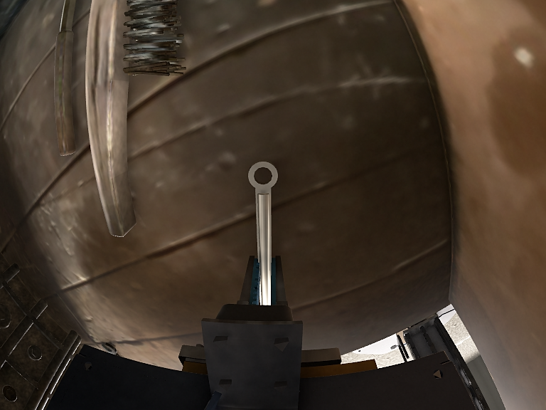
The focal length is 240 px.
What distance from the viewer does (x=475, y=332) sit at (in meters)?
0.159

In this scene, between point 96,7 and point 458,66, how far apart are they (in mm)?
237

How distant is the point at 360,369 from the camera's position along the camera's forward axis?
0.238 feet

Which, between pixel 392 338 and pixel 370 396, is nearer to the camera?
pixel 370 396

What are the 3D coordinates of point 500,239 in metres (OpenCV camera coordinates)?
(0.160, 0.024, 0.110)

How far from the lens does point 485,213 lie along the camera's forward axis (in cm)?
12.3

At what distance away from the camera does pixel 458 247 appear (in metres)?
0.173

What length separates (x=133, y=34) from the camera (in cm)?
10.2

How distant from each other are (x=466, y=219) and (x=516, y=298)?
0.261 feet

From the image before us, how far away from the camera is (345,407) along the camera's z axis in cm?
5.6

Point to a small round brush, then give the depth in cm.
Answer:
[63, 107], 12.3 cm

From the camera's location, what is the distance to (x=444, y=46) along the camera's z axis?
0.095 meters

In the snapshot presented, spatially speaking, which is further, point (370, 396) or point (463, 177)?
point (463, 177)

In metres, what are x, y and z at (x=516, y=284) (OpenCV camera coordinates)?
(0.172, 0.056, 0.096)

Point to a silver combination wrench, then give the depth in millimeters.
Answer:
(265, 228), 145 millimeters

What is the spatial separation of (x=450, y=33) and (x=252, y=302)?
0.195 meters

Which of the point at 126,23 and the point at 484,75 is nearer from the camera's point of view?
the point at 484,75

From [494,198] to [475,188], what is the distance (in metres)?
0.020

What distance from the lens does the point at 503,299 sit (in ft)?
0.366

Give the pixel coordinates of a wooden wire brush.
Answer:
(106,132)
